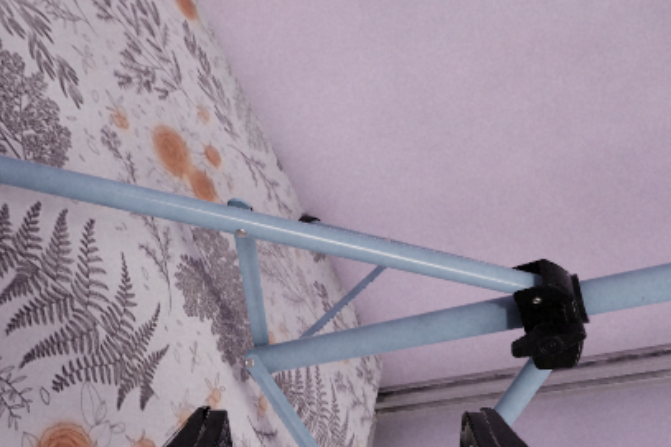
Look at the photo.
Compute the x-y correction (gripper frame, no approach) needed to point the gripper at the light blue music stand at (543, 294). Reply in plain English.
It's 10.3 cm to the right and 8.1 cm down.
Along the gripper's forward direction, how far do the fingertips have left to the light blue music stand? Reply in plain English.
Estimated 17.8 cm.
